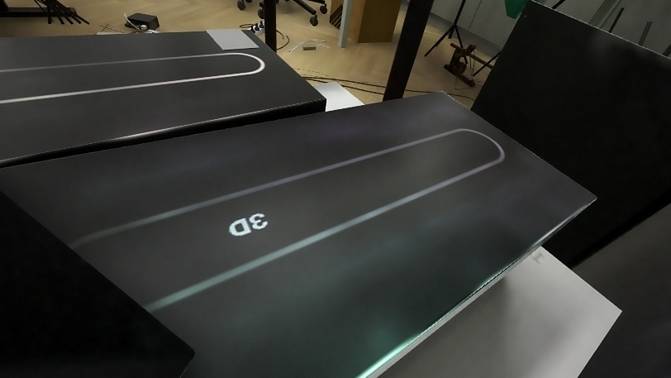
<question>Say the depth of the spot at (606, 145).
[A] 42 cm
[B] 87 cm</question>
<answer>A</answer>
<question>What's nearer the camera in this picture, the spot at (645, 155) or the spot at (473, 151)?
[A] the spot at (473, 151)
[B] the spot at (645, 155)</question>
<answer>A</answer>
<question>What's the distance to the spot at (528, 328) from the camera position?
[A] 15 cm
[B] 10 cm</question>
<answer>A</answer>
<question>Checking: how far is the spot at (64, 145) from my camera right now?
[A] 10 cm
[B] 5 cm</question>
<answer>A</answer>
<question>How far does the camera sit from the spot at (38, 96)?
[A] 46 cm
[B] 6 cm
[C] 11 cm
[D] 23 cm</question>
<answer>C</answer>
